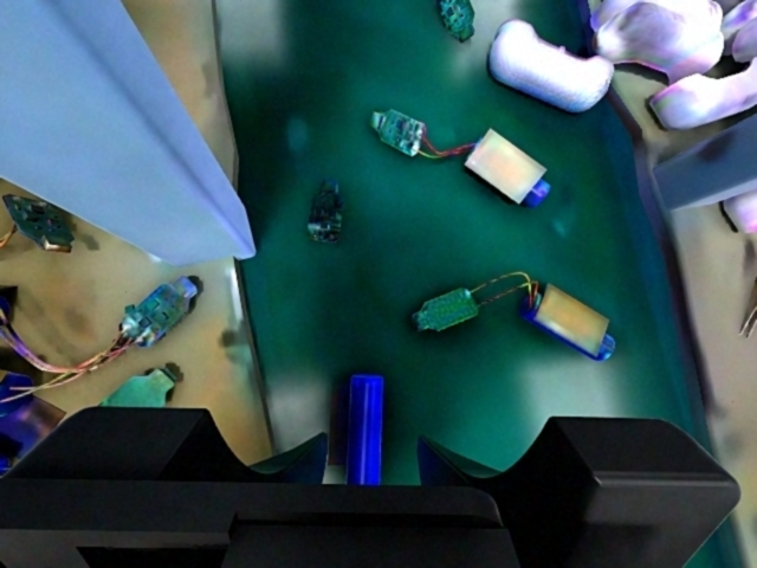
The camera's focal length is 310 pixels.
how much to nudge the hand left or right for the electronic component at (506, 174)
a. left by 0.089 m
b. right by 0.089 m
Answer: b
how much to nudge the hand left or right for the blue battery at (353, 438)
Answer: left by 0.011 m
how much to nudge the hand left or right for the circuit board at (332, 206)
a. right by 0.027 m
b. left by 0.027 m
Answer: b
how much to nudge the hand left or right for pixel (19, 402)
a. left by 0.172 m
b. right by 0.172 m
Answer: a
how much to nudge the hand left or right for pixel (684, 39)
a. right by 0.214 m
b. left by 0.214 m
Answer: a
how much to nudge the hand left or right for pixel (201, 213)
a. left by 0.069 m
b. right by 0.069 m
Answer: a
If the hand keeps moving straight where it points, how far until the fingertips are level with the electronic component at (506, 174)?
a. 0.035 m
b. 0.118 m
c. 0.064 m
Answer: b
How far past the fingertips, in the pointing direction, is the circuit board at (332, 206)?
a. 0.059 m
b. 0.105 m
Answer: b
